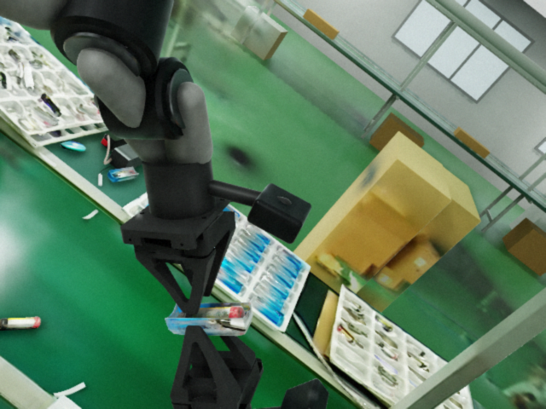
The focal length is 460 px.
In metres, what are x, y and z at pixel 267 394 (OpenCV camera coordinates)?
(-0.011, 0.381, 0.921)

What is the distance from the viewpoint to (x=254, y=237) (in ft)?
4.213

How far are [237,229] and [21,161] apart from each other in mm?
536

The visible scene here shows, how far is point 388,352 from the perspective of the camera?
1.220 meters

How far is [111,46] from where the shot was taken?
26.7cm

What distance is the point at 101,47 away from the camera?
0.269 meters

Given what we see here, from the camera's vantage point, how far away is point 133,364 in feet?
2.620

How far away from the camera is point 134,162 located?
118.2 cm

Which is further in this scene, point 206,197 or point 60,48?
point 206,197

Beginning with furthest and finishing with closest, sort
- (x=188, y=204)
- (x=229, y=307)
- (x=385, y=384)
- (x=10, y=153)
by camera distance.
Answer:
(x=385, y=384) > (x=10, y=153) > (x=229, y=307) > (x=188, y=204)

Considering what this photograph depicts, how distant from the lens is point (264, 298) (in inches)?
43.70

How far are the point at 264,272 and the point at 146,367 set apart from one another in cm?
43.3

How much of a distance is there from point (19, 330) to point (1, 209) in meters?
0.271

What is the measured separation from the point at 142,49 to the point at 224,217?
0.177 metres

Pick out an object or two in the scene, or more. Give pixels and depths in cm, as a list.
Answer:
- white cable [336, 377]: 104.8 cm
- tray [346, 356]: 110.9 cm
- battery [31, 324]: 73.1 cm

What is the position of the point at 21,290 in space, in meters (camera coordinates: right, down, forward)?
(-0.426, 0.145, 0.780)

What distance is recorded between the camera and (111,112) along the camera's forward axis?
1.037 feet

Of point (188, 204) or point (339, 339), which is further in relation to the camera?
point (339, 339)
